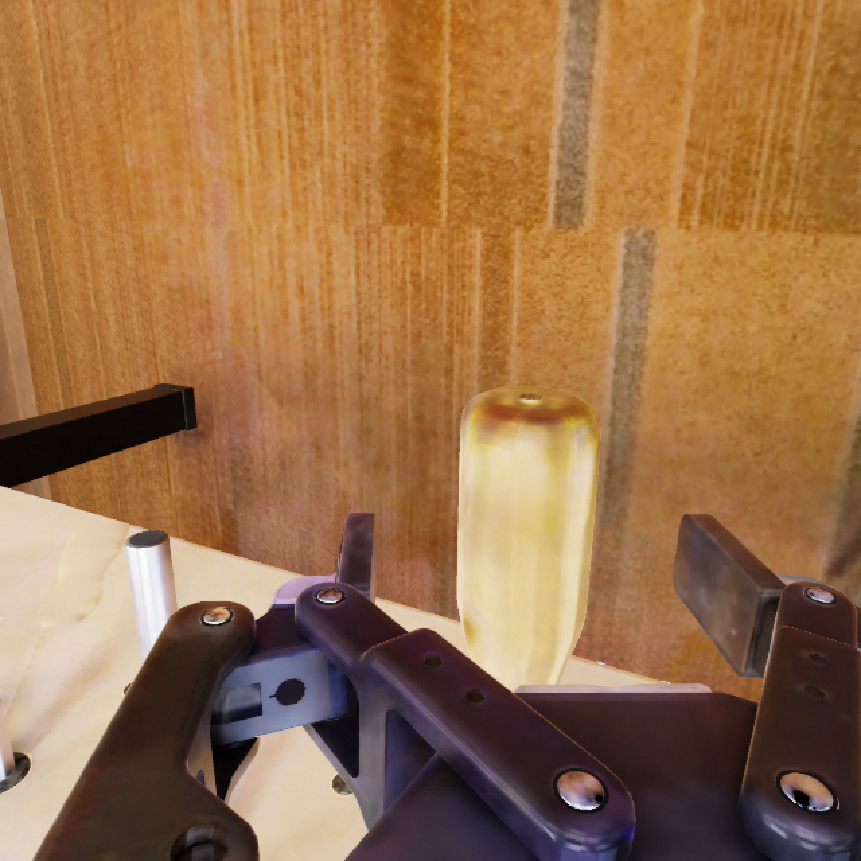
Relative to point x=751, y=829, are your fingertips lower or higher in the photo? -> In the photo, the fingertips appear higher than point x=751, y=829.
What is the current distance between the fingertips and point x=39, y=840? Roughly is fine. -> Distance from the claw tips to point x=39, y=840 is estimated at 13 inches.
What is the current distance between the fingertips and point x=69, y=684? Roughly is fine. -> Distance from the claw tips to point x=69, y=684 is estimated at 16 inches.
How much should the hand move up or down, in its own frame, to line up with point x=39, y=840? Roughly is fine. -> For the arm to point straight at point x=39, y=840, its up/down shift in the end effector's frame is 9 inches down.
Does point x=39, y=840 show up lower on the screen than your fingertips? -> Yes.
